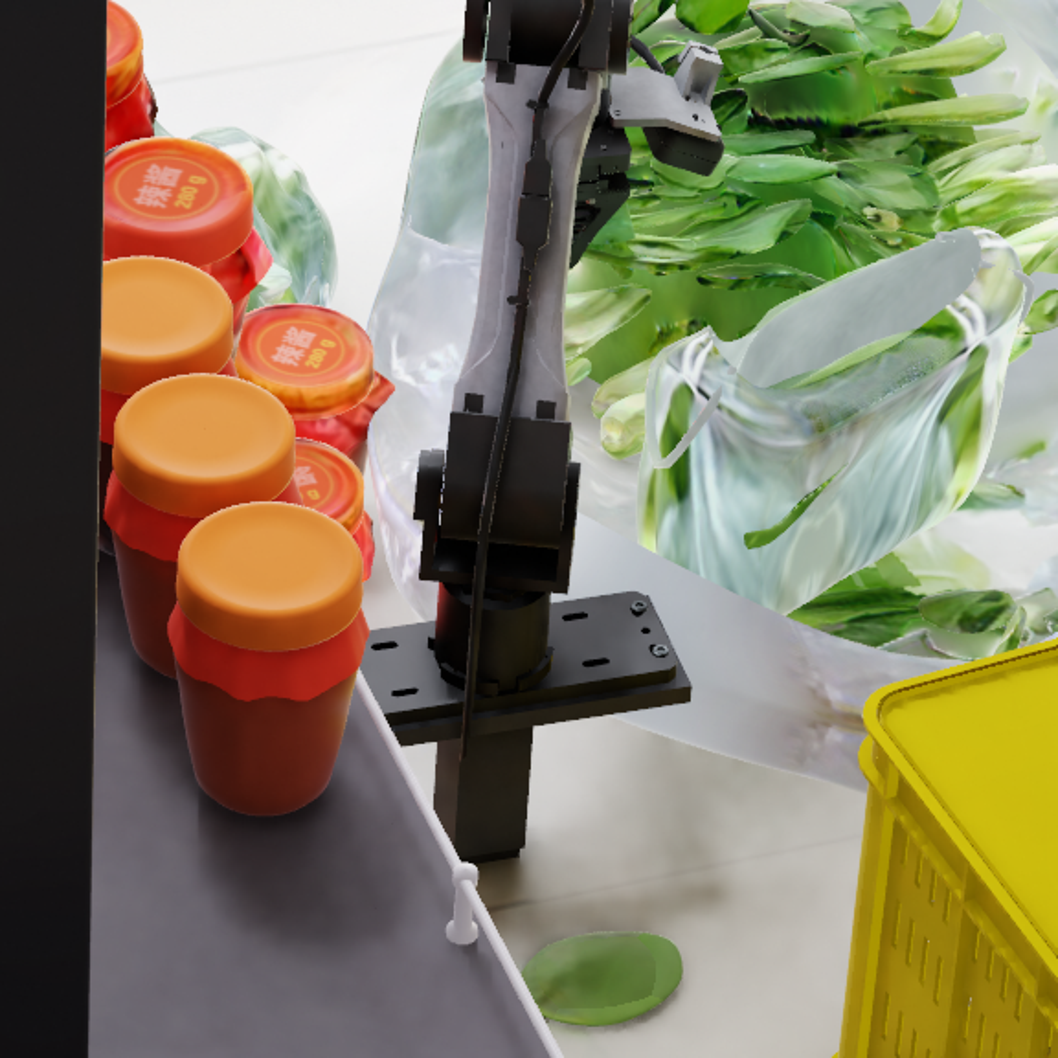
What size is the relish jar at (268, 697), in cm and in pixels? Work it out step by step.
True span ≈ 14.9 cm
Opposite edges: (268, 501), (268, 815)
Span in the image = 815 - 501 = 314 px
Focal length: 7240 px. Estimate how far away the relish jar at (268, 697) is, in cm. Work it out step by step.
Depth = focal length × true span / span in the image = 7240 × 14.9 / 314 = 343.6 cm
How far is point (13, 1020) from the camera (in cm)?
311.8
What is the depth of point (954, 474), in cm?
426.5
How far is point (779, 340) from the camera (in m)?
4.259
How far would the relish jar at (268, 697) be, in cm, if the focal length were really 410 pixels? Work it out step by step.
Depth = focal length × true span / span in the image = 410 × 14.9 / 314 = 19.5 cm
